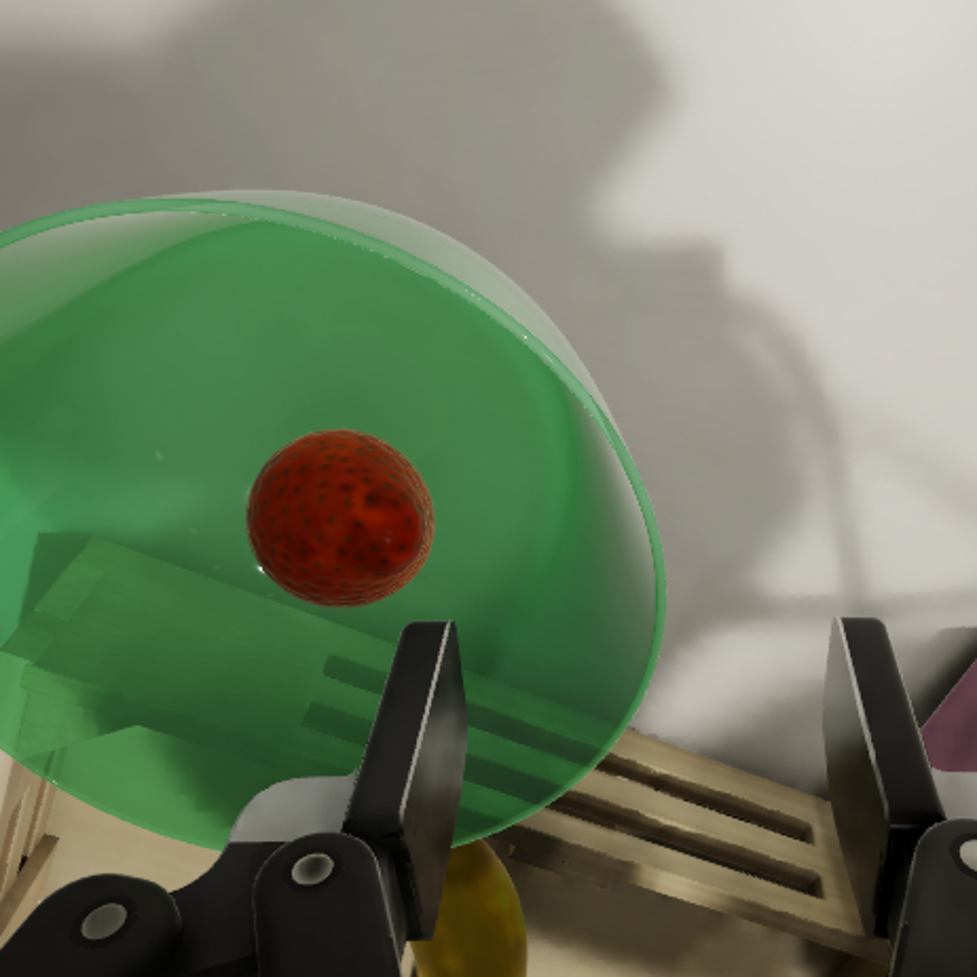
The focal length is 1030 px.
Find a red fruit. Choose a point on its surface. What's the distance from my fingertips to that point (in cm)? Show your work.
Where the fingertips would meet: at (645, 654), depth ≈ 14.8 cm
Red fruit: at (371, 531), depth ≈ 22.7 cm
Ahead = object depth − fingertip depth = 22.7 − 14.8 = 7.9 cm
Right of the fingertips ≈ -6.0 cm
Down from the fingertips ≈ -1.8 cm
Total distance = √(ahead² + right² + down²) = √(7.9² + (-6.0)² + (-1.8)²) = 10.1 cm
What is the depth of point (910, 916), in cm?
9.5
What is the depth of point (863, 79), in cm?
22.6
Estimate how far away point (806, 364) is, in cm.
26.3
